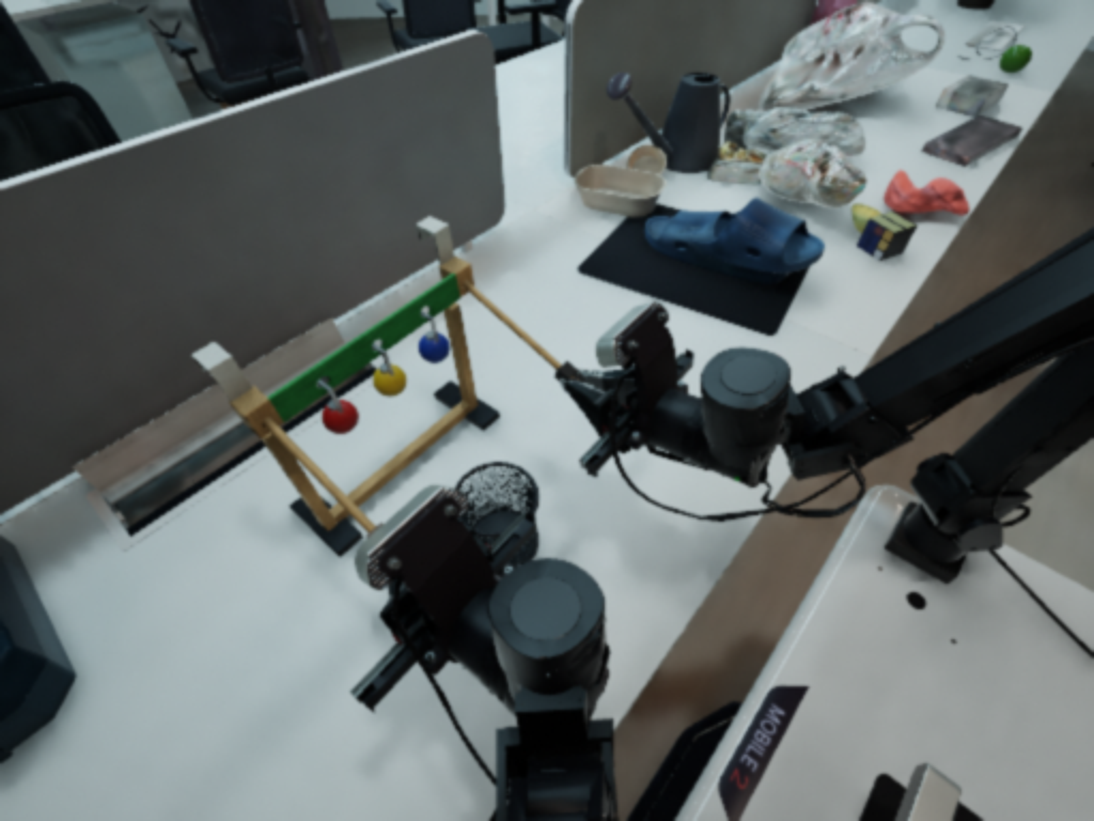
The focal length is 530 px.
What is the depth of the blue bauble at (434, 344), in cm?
58.0
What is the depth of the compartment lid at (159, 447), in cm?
68.7
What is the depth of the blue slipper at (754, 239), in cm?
93.1
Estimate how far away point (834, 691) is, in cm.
51.5
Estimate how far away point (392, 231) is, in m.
0.872
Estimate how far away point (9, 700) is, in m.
0.474
